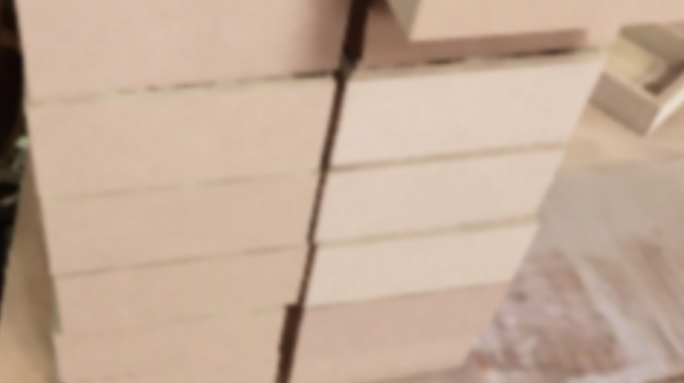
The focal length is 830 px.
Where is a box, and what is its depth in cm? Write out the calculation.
Position in the image: (97, 134)
Edges: (29, 131), (326, 134)
Apparent span = √((326 − 29)² + (134 − 131)²) = 297 px
True span ≈ 13.0 cm
Depth = focal length × true span / apparent span = 830 × 13.0 / 297 = 36.3 cm
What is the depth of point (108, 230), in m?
0.390
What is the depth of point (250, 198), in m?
0.399
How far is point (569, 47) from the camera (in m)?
0.387
